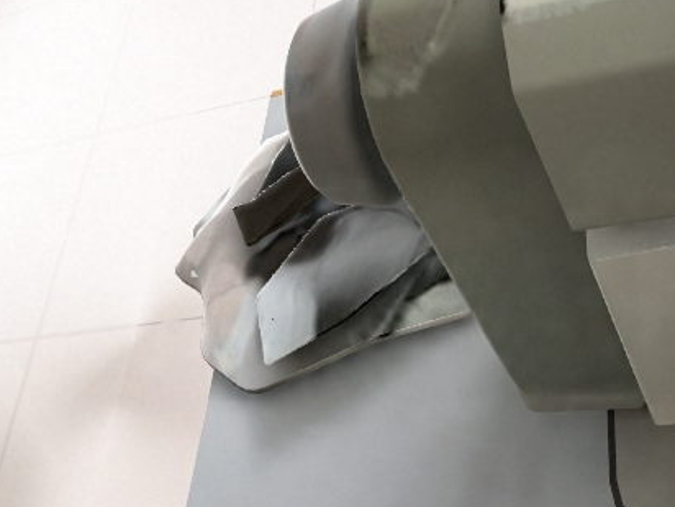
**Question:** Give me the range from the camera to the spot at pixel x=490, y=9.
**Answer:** Roughly 31.6 cm.

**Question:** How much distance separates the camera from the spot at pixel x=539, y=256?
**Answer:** Roughly 37.2 cm.

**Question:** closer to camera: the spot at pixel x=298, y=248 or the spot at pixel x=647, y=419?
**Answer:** The spot at pixel x=647, y=419.

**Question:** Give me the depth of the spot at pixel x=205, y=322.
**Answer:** Roughly 58.4 cm.

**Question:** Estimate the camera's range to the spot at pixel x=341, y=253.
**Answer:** Roughly 53.1 cm.

